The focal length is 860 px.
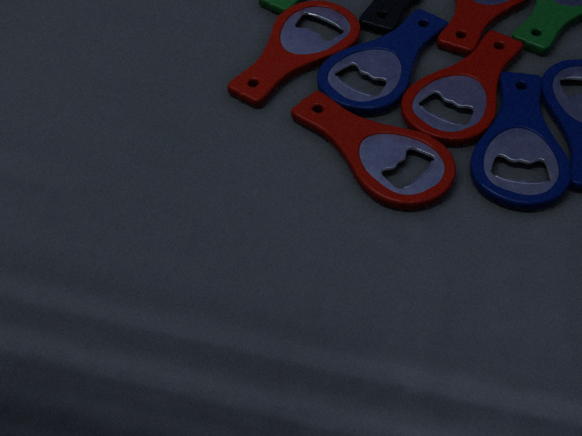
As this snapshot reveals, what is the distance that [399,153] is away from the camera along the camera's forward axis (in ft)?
1.429

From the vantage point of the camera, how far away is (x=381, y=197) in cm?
41.7

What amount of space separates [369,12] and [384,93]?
0.069m

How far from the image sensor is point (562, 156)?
1.419 ft

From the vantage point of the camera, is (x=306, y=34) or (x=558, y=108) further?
(x=306, y=34)

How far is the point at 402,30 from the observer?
1.623ft

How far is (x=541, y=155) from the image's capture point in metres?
0.434

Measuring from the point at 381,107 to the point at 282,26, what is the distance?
0.280 feet

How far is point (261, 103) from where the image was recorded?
0.463 metres

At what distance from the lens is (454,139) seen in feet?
1.448

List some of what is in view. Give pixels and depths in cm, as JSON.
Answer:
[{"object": "blue bottle opener", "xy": [515, 124], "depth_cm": 44.7}, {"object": "red bottle opener", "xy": [364, 142], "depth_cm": 44.1}]

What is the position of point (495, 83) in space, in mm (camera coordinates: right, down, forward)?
(111, -73, 467)

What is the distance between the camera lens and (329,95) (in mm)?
462

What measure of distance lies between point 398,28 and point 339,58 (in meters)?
0.043

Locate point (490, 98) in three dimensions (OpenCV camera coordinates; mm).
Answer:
(106, -64, 459)

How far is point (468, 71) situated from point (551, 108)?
0.049 meters
